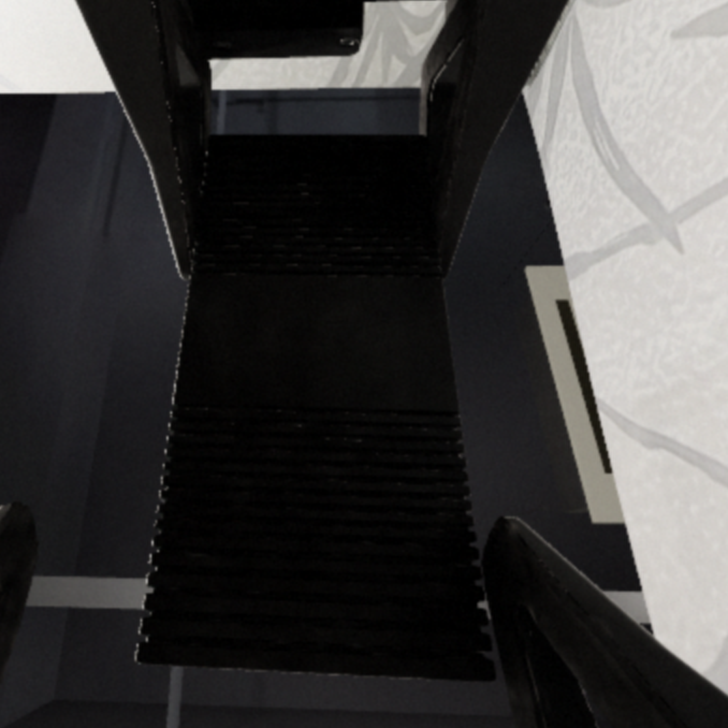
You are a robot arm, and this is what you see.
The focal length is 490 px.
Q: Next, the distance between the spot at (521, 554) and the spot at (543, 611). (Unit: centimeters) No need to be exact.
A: approx. 1 centimeter
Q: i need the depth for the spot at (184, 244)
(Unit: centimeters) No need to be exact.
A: approx. 13 centimeters
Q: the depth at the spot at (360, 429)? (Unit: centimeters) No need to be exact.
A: approx. 11 centimeters
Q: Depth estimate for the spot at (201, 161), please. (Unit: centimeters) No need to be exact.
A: approx. 15 centimeters
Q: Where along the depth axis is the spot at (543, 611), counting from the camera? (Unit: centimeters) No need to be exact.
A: approx. 8 centimeters
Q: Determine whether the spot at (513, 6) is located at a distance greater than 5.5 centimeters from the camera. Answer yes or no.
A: yes
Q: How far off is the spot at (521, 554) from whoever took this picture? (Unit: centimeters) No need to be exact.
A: approx. 9 centimeters
